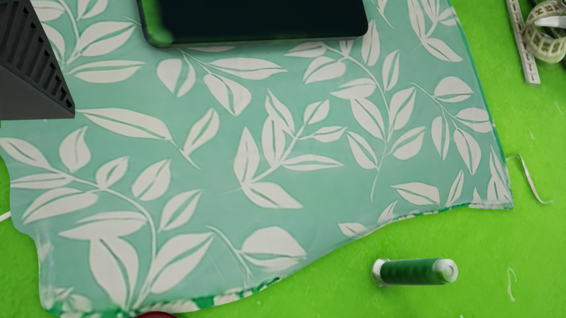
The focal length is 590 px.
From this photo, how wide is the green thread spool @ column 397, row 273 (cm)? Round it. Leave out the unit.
2
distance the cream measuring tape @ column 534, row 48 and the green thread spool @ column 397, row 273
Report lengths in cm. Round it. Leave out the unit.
29
